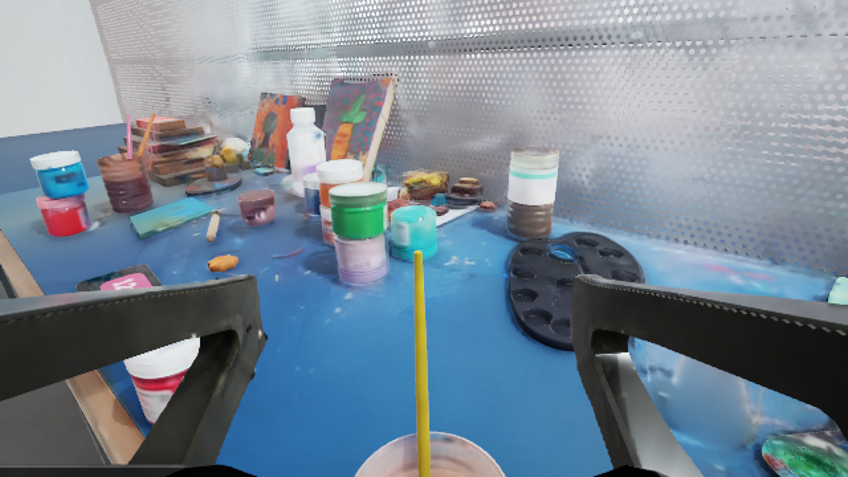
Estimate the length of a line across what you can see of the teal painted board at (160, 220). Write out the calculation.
True span ≈ 12.0 cm
Endpoints: (133, 229), (206, 205)
Span in the image = sqrt((206 - 133)^2 + (229 - 205)^2) = 77 px
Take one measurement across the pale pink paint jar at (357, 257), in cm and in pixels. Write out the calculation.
True span ≈ 5.9 cm
Endpoints: (336, 259), (388, 255)
Span in the image = sqrt((388 - 336)^2 + (259 - 255)^2) = 52 px
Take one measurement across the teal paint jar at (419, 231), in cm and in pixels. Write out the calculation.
True span ≈ 5.5 cm
Endpoints: (392, 233), (435, 231)
Span in the image = sqrt((435 - 392)^2 + (233 - 231)^2) = 43 px
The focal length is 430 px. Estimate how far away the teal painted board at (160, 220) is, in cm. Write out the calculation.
Depth = focal length * true span / span in the image = 430 * 12.0 / 77 = 67.0 cm
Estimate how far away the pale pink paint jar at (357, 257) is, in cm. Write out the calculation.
Depth = focal length * true span / span in the image = 430 * 5.9 / 52 = 48.8 cm
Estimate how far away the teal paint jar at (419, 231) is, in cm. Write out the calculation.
Depth = focal length * true span / span in the image = 430 * 5.5 / 43 = 55.0 cm
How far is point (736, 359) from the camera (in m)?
0.046
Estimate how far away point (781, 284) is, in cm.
46.7
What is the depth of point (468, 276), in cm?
50.8
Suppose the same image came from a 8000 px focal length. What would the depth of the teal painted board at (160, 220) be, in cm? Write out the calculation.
Depth = focal length * true span / span in the image = 8000 * 12.0 / 77 = 1246.8 cm
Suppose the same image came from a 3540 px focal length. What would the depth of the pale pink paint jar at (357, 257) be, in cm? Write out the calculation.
Depth = focal length * true span / span in the image = 3540 * 5.9 / 52 = 401.7 cm
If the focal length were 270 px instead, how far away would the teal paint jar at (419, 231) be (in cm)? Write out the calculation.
Depth = focal length * true span / span in the image = 270 * 5.5 / 43 = 34.5 cm
